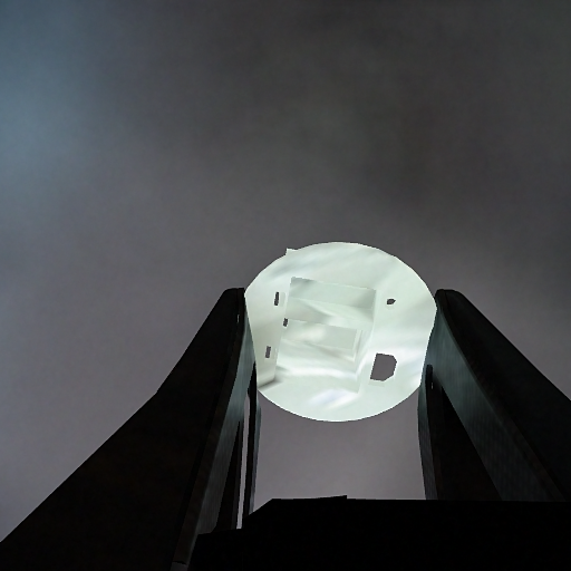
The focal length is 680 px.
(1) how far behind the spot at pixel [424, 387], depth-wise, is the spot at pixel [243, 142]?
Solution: 0.049 m
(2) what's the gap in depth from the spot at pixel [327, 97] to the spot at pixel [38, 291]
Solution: 0.028 m
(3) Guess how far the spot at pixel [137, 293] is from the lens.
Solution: 0.181 m
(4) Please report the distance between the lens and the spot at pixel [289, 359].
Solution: 0.121 m
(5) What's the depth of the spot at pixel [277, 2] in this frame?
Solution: 0.143 m
